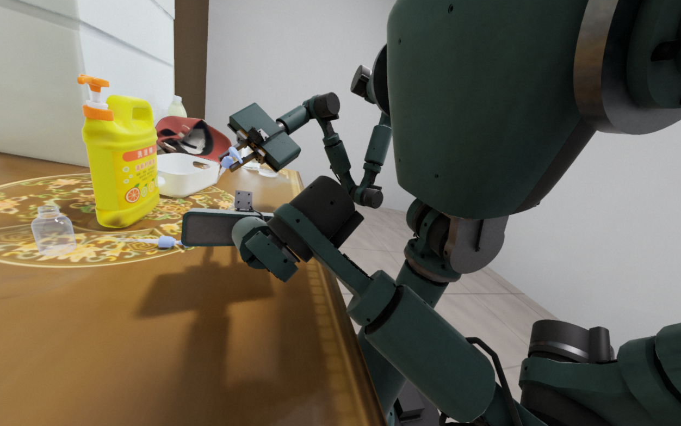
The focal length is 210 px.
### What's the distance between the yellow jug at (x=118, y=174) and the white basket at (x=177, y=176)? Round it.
17 centimeters

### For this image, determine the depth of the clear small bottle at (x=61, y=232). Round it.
31 centimeters

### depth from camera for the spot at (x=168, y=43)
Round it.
83 centimeters

